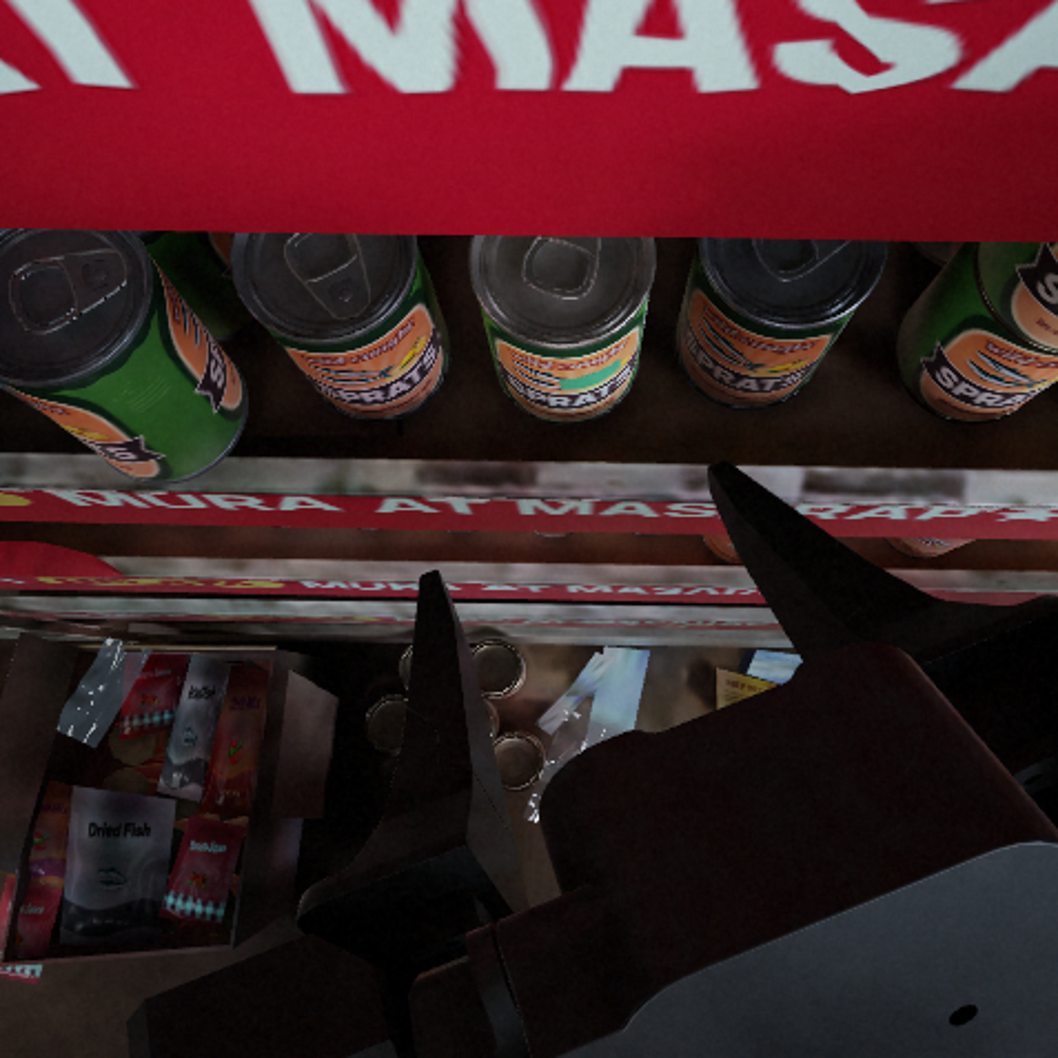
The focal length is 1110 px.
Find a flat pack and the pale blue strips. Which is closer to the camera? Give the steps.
Flat pack: pixel (138, 839), depth ≈ 109.2 cm
Pale blue strips: pixel (615, 702), depth ≈ 128.9 cm
Depths: 109.2 < 128.9
Closer: flat pack
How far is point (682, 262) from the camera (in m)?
0.41
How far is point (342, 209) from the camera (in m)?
0.15
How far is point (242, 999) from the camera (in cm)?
15.7
